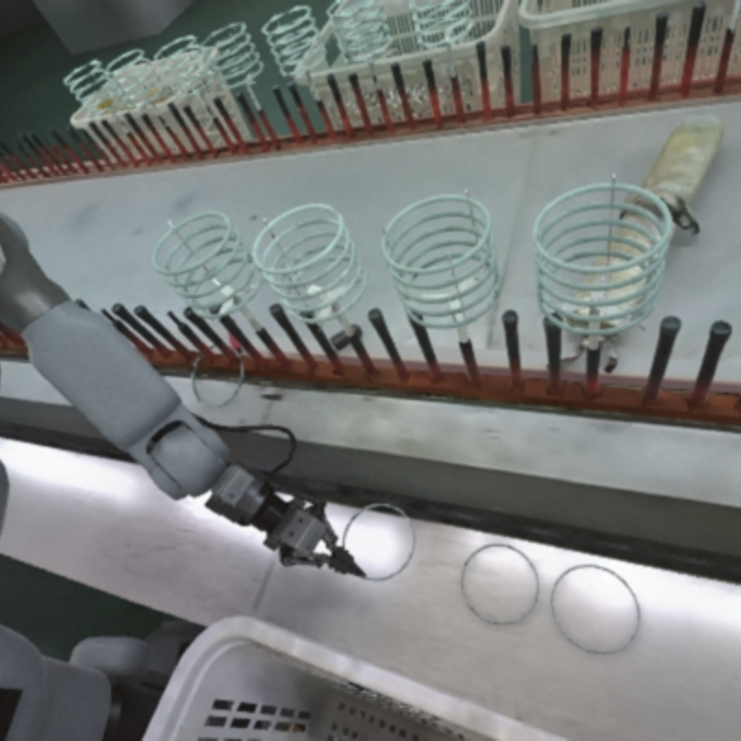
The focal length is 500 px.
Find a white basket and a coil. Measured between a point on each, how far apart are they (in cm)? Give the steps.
White basket: at (256, 647), depth ≈ 68.2 cm
Coil: at (462, 310), depth ≈ 50.1 cm
Gap in the image plane ≈ 50.4 cm
Depth gap = 68.2 - 50.1 = 18.1 cm
Total distance = sqrt(gap in the image plane^2 + depth gap^2) = sqrt(50.4^2 + 18.1^2) = 53.6 cm
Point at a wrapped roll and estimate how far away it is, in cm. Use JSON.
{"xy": [678, 171], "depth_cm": 73.5}
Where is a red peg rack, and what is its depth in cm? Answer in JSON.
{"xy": [401, 378], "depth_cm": 73.3}
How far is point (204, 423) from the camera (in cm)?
67.0
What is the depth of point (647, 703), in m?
0.608
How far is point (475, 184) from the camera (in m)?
0.974
